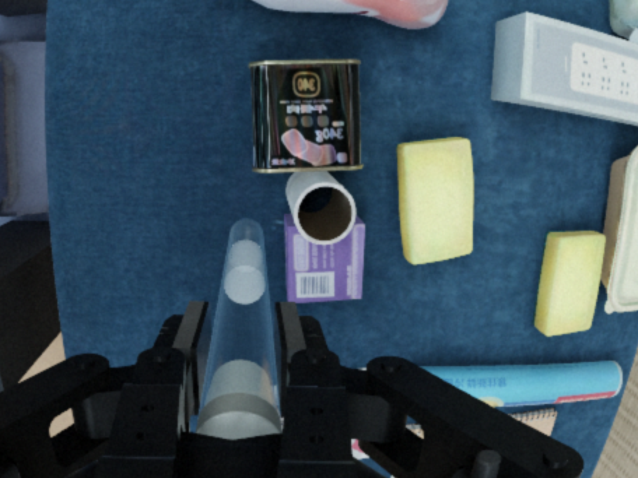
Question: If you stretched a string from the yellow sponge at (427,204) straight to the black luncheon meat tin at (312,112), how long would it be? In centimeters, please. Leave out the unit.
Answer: 13.3

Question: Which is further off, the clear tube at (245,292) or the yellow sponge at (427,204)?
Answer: yellow sponge

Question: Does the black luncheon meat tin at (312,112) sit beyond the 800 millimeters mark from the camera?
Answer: No

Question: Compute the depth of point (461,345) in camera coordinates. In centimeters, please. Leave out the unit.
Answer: 51.6

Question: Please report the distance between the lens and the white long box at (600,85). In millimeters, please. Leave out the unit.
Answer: 392

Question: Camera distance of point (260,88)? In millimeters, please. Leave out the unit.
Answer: 376

